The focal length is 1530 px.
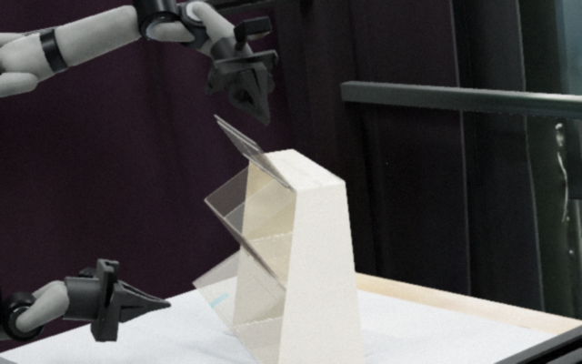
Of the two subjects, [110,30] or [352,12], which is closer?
[110,30]

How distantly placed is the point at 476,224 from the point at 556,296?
0.268 metres

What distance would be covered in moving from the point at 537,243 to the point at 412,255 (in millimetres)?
299

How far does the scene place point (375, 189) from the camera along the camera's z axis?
354.8 centimetres

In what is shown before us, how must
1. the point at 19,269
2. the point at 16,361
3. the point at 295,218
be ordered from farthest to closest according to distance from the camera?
the point at 19,269 > the point at 16,361 > the point at 295,218

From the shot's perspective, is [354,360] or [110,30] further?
[110,30]

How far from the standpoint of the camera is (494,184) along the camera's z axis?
135.46 inches

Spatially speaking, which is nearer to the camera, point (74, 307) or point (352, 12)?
point (74, 307)

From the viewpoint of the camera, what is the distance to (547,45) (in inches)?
135.24

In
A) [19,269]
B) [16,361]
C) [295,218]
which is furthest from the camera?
[19,269]

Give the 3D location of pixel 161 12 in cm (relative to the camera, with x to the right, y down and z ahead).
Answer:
(-18.8, -24.5, 221.3)

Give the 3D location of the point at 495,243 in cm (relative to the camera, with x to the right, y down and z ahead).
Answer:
(46.5, 14.0, 348.3)

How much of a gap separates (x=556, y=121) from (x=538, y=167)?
5.12 inches

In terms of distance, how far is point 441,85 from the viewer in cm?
330.4

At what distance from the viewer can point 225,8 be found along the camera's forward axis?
3.251m

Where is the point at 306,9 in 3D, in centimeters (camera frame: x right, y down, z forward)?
(3.6, -38.6, 342.2)

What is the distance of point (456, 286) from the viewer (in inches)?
134.56

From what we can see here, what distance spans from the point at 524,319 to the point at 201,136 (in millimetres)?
1482

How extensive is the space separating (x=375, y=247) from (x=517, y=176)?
1.331 ft

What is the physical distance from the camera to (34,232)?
3274 millimetres

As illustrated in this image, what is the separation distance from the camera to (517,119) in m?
3.346

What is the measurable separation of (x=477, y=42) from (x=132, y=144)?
31.51 inches

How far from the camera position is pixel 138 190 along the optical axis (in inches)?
135.22
